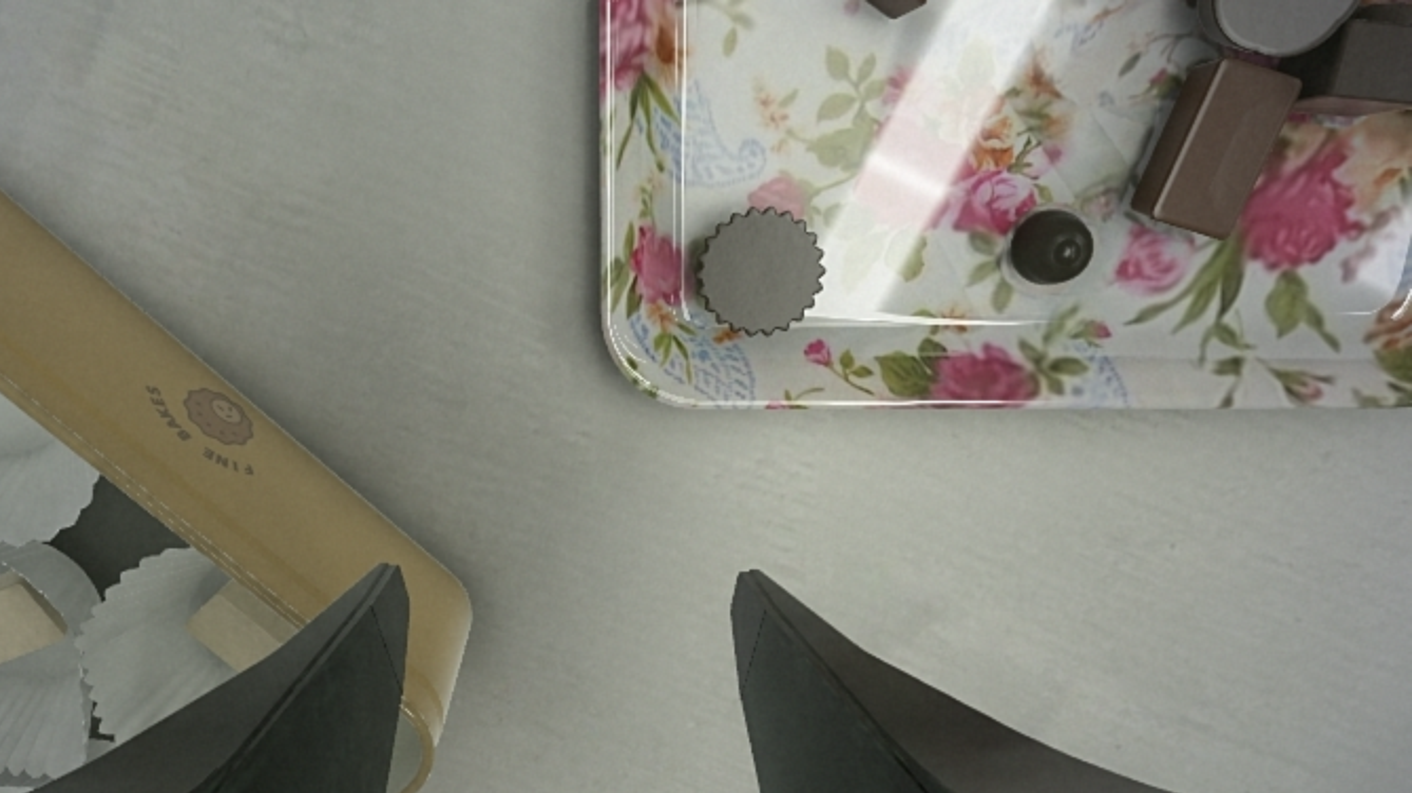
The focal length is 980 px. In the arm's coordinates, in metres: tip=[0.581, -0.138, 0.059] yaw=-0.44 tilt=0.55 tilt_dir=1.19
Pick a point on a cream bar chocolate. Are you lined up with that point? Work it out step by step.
Cream bar chocolate: pixel (7, 616)
Going straight down, the gripper lands at: (582, 365)
Gap right in the image ≈ -0.146 m
Gap up in the image ≈ -0.056 m
Image right, in the arm's axes = (cos(yaw), sin(yaw)) = (cos(-0.44), sin(-0.44)) = (0.905, -0.426)
Image up, in the arm's axes = (-sin(yaw), cos(yaw)) = (0.426, 0.905)
Move = gap right × image right + gap up × image up = -0.146 × (0.905, -0.426) + (-0.056) × (0.426, 0.905) = (-0.156, 0.012) m
Goal = tip + move = (0.581, -0.138) + (-0.156, 0.012) = (0.425, -0.126) m
Length of the move = √((-0.156)² + 0.012²) = 0.156 m
Lined up (within 0.02 m)? 0.156 ≥ 0.02, so no
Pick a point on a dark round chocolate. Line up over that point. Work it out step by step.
Dark round chocolate: pixel (762, 292)
Going straight down, the gripper lands at: (582, 365)
Gap right in the image ≈ 0.042 m
Gap up in the image ≈ 0.021 m
Image right, in the arm's axes = (cos(yaw), sin(yaw)) = (cos(-0.44), sin(-0.44)) = (0.905, -0.426)
Image up, in the arm's axes = (-sin(yaw), cos(yaw)) = (0.426, 0.905)
Move = gap right × image right + gap up × image up = 0.042 × (0.905, -0.426) + 0.021 × (0.426, 0.905) = (0.047, 0.001) m
Goal = tip + move = (0.581, -0.138) + (0.047, 0.001) = (0.628, -0.137) m
Length of the move = √(0.047² + 0.001²) = 0.047 m
Lined up before moving (within 0.02 m)? 0.047 ≥ 0.02, so no
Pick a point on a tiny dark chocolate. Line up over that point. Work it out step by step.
Tiny dark chocolate: pixel (1062, 245)
Going straight down, the gripper lands at: (582, 365)
Gap right in the image ≈ 0.109 m
Gap up in the image ≈ 0.029 m
Image right, in the arm's axes = (cos(yaw), sin(yaw)) = (cos(-0.44), sin(-0.44)) = (0.905, -0.426)
Image up, in the arm's axes = (-sin(yaw), cos(yaw)) = (0.426, 0.905)
Move = gap right × image right + gap up × image up = 0.109 × (0.905, -0.426) + 0.029 × (0.426, 0.905) = (0.111, -0.020) m
Goal = tip + move = (0.581, -0.138) + (0.111, -0.020) = (0.692, -0.158) m
Length of the move = √(0.111² + (-0.020)²) = 0.113 m
Lined up before moving (within 0.02 m)? 0.113 ≥ 0.02, so no
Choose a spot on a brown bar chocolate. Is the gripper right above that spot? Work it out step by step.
Brown bar chocolate: pixel (1233, 102)
Going straight down, the gripper lands at: (582, 365)
Gap right in the image ≈ 0.141 m
Gap up in the image ≈ 0.058 m
Image right, in the arm's axes = (cos(yaw), sin(yaw)) = (cos(-0.44), sin(-0.44)) = (0.905, -0.426)
Image up, in the arm's axes = (-sin(yaw), cos(yaw)) = (0.426, 0.905)
Move = gap right × image right + gap up × image up = 0.141 × (0.905, -0.426) + 0.058 × (0.426, 0.905) = (0.152, -0.008) m
Goal = tip + move = (0.581, -0.138) + (0.152, -0.008) = (0.733, -0.146) m
Length of the move = √(0.152² + (-0.008)²) = 0.152 m
Lined up (within 0.02 m)? 0.152 ≥ 0.02, so no
